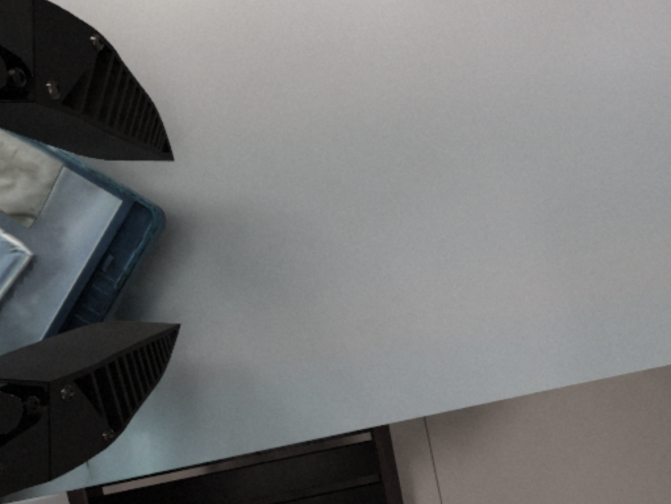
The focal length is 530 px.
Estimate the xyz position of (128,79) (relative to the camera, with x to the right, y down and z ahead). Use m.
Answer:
(-0.055, -0.046, 0.150)

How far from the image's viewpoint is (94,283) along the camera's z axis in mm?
190

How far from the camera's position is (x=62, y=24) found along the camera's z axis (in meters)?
0.124

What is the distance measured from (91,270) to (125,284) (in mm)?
12

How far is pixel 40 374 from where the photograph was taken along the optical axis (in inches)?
4.83

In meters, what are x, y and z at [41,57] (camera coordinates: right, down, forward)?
(-0.061, -0.040, 0.118)

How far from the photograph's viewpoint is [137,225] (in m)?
0.189

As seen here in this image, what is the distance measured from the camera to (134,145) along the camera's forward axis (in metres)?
0.154

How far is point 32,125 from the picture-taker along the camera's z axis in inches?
5.47

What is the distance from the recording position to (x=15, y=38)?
0.111 m

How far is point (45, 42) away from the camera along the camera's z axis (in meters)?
0.119

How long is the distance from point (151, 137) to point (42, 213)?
55mm

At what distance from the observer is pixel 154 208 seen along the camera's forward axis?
0.189 meters

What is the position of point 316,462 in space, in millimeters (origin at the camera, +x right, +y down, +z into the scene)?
(-19, 231, 565)

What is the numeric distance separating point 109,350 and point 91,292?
5.4cm
